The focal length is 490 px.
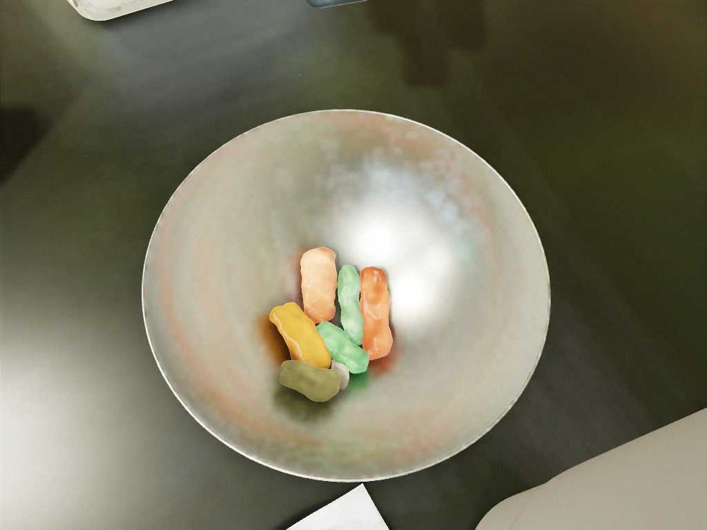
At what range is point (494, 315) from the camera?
0.17m

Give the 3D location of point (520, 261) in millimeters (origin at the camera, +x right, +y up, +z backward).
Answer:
(56, 1, -164)

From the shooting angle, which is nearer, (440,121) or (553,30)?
(440,121)

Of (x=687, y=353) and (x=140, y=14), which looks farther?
(x=140, y=14)

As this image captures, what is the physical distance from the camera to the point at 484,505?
17.2 cm

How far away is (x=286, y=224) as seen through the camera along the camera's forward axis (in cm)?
19.7

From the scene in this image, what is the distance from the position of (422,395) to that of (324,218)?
0.08m

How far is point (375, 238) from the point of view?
203 mm

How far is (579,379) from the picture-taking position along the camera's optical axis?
7.60 inches

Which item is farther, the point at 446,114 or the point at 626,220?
the point at 446,114

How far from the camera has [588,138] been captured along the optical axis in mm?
248

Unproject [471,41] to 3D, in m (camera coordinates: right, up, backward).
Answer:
(0.067, 0.126, -0.276)

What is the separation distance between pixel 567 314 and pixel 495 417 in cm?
9.2

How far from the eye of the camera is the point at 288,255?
0.20 meters

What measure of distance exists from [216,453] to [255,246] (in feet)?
0.25

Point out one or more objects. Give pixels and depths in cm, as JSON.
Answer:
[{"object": "gummy sweet", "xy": [370, 297], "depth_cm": 19.4}]

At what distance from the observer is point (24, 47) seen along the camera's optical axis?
26.0cm

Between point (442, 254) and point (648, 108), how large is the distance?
0.16 m
